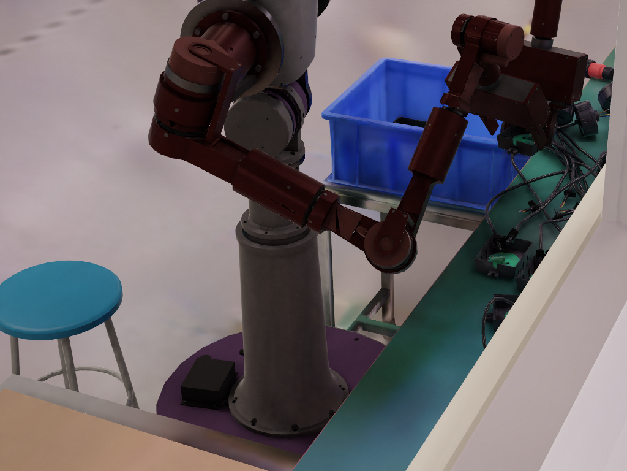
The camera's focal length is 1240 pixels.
| the black cord at (499, 239) camera distance (m) | 2.11 |
| nearer of the black housing at (485, 259) and point (385, 177) | black housing at (485, 259) |
| d_depth(point (391, 117), point (164, 126)) (m) | 1.10 |
| which farther point (574, 125) or point (384, 62) | point (384, 62) |
| point (430, 160) z-depth (m) | 1.87 |
